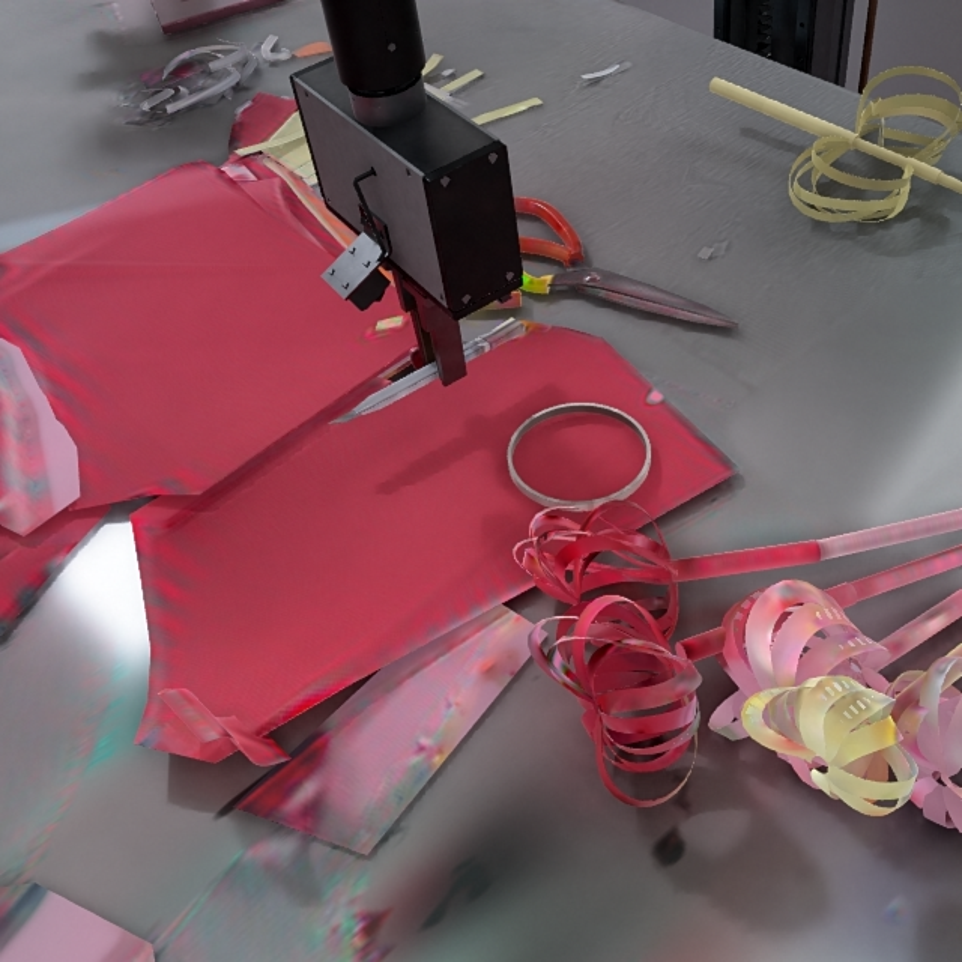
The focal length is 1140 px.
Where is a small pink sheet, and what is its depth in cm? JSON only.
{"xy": [435, 681], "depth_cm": 58.4}
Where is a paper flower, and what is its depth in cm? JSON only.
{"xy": [856, 753], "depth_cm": 43.7}
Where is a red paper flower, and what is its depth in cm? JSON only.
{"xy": [653, 690], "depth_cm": 48.0}
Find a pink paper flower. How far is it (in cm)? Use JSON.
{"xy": [753, 669], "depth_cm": 49.8}
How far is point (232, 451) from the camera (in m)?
0.699
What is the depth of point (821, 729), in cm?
44.3
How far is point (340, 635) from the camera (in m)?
0.592
